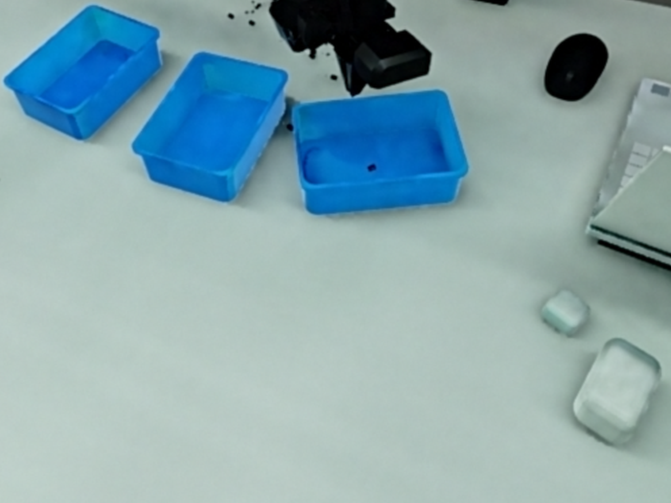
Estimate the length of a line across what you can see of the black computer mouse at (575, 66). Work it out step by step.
True size ≈ 5.9 cm
Opposite edges: (552, 55), (599, 78)
Size in the image = √((599 − 552)² + (78 − 55)²) = 52 px
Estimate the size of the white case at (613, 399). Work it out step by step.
True size ≈ 7.7 cm
Opposite edges: (597, 432), (640, 348)
Size in the image = √((640 − 597)² + (432 − 348)²) = 94 px
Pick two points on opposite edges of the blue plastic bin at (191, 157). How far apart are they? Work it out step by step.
True size ≈ 12.8 cm
Opposite edges: (165, 95), (262, 150)
Size in the image = √((262 − 165)² + (150 − 95)²) = 112 px
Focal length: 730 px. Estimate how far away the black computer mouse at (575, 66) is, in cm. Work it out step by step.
Depth = focal length × true size / size in the image = 730 × 5.9 / 52 = 82.8 cm
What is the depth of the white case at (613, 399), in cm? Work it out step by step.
Depth = focal length × true size / size in the image = 730 × 7.7 / 94 = 59.8 cm
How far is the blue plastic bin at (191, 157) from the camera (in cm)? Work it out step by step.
Depth = focal length × true size / size in the image = 730 × 12.8 / 112 = 83.4 cm
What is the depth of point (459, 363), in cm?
66.0
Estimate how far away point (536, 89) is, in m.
0.856
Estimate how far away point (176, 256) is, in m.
0.763
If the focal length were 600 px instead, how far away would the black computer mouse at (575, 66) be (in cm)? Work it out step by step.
Depth = focal length × true size / size in the image = 600 × 5.9 / 52 = 68.1 cm
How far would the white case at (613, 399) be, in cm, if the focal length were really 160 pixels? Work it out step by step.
Depth = focal length × true size / size in the image = 160 × 7.7 / 94 = 13.1 cm
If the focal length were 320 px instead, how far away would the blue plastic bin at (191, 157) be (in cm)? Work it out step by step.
Depth = focal length × true size / size in the image = 320 × 12.8 / 112 = 36.6 cm
